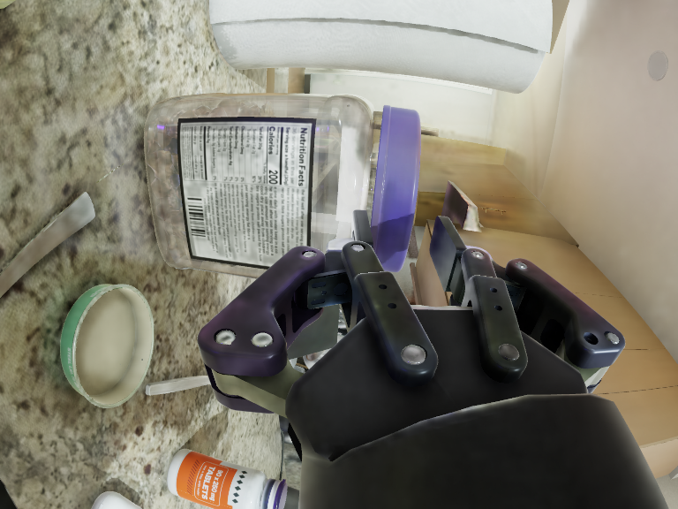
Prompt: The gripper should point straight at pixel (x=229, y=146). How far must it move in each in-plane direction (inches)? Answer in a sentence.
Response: To line the gripper up with pixel (x=229, y=146), it should move 3.6 inches to the left and 1.6 inches up.

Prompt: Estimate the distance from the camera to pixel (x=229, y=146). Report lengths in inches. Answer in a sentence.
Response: Looking through the camera, pixel (x=229, y=146) is about 6.8 inches away.

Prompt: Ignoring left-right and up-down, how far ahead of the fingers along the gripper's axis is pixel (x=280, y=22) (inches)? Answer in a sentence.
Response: The along-axis distance from the fingertips to pixel (x=280, y=22) works out to 5.4 inches.

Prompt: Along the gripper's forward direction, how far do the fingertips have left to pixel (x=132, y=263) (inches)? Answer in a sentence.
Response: The axial distance from the jaws to pixel (x=132, y=263) is 0.3 inches.

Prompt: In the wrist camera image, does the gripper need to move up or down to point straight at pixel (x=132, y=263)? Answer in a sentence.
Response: Going by the hand-eye camera, the hand must shift toward pixel (x=132, y=263) down.

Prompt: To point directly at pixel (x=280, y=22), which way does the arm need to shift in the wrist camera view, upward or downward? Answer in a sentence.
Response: In the camera picture, the vertical way to aim at pixel (x=280, y=22) is up.

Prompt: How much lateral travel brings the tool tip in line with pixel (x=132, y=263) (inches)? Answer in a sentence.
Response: Taken left-right from the claw, pixel (x=132, y=263) is located 6.5 inches to the left.

